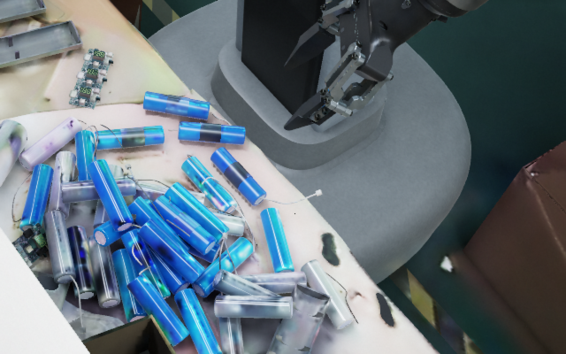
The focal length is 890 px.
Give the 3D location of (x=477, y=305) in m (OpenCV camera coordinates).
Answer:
(0.354, 0.235, 1.627)

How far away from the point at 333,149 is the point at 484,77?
706 mm

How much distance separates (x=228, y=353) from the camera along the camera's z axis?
73.3 cm

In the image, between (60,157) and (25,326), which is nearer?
(25,326)

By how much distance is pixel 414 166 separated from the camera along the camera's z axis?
1.434 metres

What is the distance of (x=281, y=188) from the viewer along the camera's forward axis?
2.802 ft

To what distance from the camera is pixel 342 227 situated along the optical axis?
135.0 centimetres

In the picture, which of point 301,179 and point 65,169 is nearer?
point 65,169

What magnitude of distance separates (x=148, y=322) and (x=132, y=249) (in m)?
0.075

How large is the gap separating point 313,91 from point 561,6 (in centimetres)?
109.1

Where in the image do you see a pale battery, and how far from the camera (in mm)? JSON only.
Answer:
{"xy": [270, 305], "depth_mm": 731}

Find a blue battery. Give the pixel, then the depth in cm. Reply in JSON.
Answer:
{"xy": [165, 250], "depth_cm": 75.0}

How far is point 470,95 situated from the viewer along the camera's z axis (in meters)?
1.916

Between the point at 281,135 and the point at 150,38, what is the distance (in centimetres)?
34.1

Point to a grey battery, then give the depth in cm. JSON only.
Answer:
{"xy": [53, 221], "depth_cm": 76.0}

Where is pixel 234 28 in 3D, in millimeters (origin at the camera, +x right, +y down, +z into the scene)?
(-83, -254, 1530)

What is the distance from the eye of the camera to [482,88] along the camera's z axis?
1.932 m

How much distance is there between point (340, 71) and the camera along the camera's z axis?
729 mm

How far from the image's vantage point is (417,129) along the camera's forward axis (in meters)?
1.477

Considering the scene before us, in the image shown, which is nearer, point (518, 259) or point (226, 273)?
point (226, 273)

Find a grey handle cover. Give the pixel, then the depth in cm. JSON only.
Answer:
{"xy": [57, 37], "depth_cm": 90.5}
